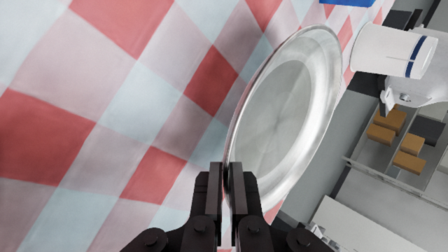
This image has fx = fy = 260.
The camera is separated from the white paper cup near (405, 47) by 33 cm.
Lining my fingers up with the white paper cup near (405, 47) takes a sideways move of 23 cm right.
